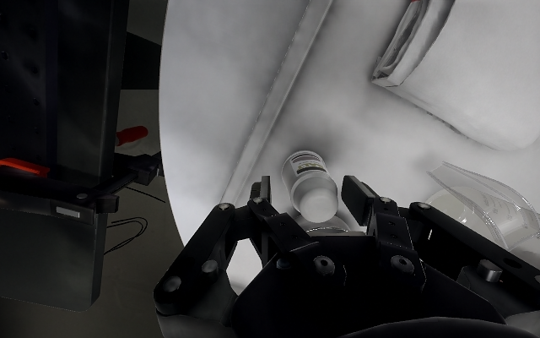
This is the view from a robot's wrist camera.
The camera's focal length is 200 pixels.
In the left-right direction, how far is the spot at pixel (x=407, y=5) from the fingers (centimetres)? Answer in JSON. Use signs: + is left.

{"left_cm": -8.0}

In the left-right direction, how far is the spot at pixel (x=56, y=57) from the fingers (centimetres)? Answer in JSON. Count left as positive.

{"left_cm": 20.1}

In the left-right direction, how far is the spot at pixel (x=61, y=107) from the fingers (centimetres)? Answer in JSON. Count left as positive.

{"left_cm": 21.2}

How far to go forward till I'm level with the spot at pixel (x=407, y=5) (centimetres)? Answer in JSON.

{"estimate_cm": 4.5}

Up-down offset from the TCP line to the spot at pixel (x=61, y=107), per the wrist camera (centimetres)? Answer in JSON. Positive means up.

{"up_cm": 5.8}

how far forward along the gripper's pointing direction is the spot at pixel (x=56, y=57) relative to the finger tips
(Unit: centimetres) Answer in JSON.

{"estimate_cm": 3.8}

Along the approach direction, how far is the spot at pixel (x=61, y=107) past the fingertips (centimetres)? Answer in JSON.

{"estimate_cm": 3.9}

